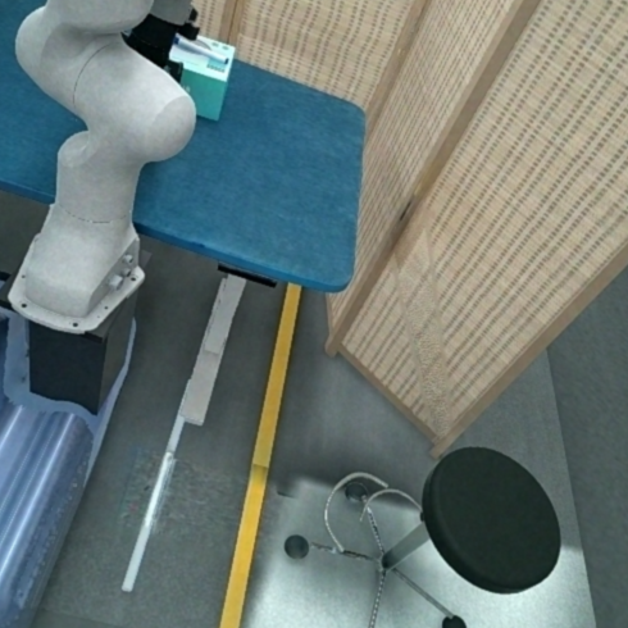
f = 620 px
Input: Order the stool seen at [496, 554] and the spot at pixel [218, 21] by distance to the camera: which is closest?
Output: The stool seen at [496, 554] sits closer.
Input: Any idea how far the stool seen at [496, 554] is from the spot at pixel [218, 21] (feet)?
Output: 5.3 feet or so.
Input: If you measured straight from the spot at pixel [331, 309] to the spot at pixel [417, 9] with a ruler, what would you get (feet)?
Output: Around 3.1 feet.
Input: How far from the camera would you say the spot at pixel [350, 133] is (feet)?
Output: About 5.2 feet.
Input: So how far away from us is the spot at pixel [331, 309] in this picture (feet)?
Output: Close to 6.9 feet.
